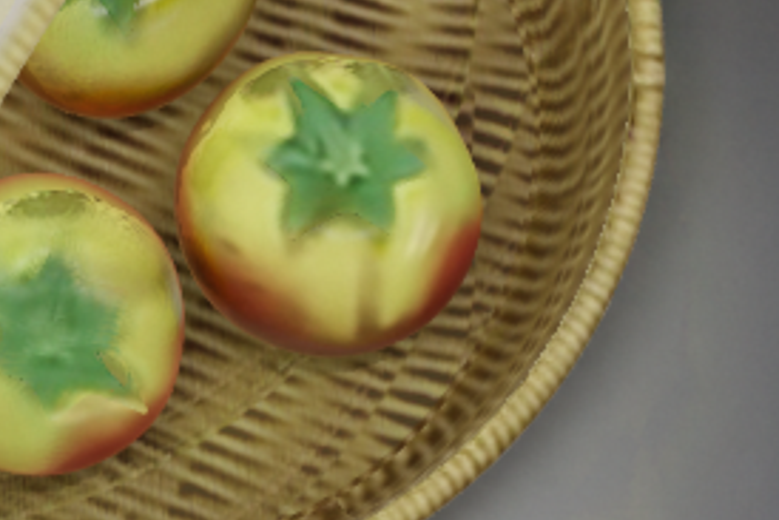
I need the width of the yellow red tomato at column 348, row 194. Report lengths in millimeters. 73
depth of the yellow red tomato at column 348, row 194
Report lengths in millimeters. 948
